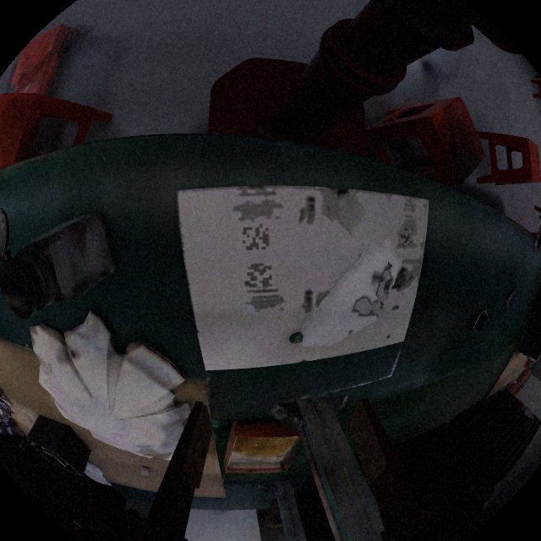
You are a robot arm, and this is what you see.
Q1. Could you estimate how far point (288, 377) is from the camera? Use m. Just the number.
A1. 0.264

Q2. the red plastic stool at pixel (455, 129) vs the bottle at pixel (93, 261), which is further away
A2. red plastic stool

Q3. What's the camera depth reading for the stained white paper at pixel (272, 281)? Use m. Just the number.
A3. 0.217

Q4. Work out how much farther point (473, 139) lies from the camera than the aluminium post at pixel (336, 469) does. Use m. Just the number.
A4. 0.345

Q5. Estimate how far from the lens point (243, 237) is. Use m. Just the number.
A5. 0.200

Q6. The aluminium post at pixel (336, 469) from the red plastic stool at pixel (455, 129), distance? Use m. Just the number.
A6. 0.965

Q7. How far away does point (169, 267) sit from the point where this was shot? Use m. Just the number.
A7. 0.200

